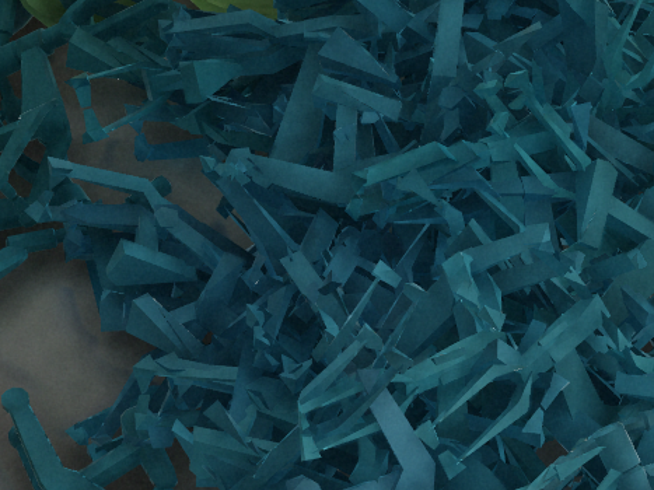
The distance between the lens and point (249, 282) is 64.1 centimetres.
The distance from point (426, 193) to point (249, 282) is 3.8 centimetres.
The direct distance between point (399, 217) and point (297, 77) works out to 4.9 centimetres.
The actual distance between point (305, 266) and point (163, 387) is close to 3.4 centimetres.
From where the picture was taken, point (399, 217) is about 63.5 centimetres away.
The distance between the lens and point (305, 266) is 62.9 centimetres.
